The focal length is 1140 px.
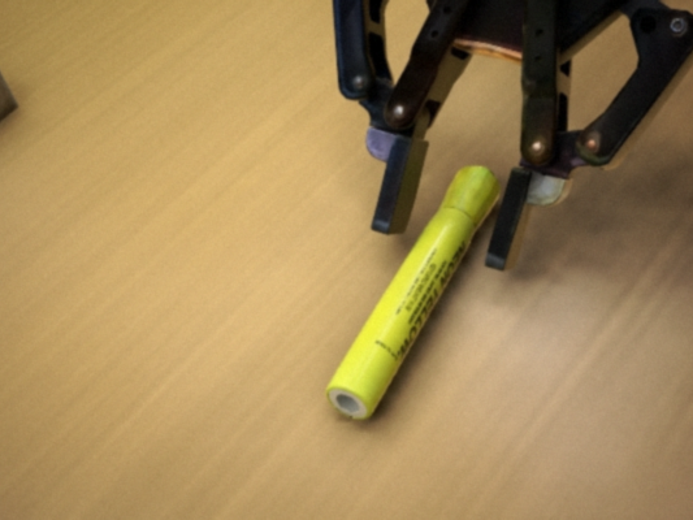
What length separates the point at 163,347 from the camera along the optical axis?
409mm

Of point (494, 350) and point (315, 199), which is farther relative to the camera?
point (315, 199)

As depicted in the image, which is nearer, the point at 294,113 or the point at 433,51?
the point at 433,51

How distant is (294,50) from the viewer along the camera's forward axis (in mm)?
523

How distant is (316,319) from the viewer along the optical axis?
0.416 metres

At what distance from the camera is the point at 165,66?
51.8 centimetres

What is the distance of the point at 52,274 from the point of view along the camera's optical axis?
0.435 m

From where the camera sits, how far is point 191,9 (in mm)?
546

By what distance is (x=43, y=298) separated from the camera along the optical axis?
0.427 meters

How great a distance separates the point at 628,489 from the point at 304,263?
0.481 ft

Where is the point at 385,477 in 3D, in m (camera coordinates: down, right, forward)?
(0.071, 0.013, 0.370)

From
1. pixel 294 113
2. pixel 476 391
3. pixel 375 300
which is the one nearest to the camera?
pixel 476 391

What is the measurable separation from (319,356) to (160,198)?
0.105 metres

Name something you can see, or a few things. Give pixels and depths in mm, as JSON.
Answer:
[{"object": "yellow marker", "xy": [389, 316], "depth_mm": 392}]

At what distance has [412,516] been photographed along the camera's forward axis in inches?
14.18

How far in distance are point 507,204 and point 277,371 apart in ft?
0.327

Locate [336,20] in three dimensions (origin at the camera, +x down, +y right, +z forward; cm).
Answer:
(-8.8, -0.4, 41.7)

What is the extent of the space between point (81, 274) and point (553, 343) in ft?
0.584
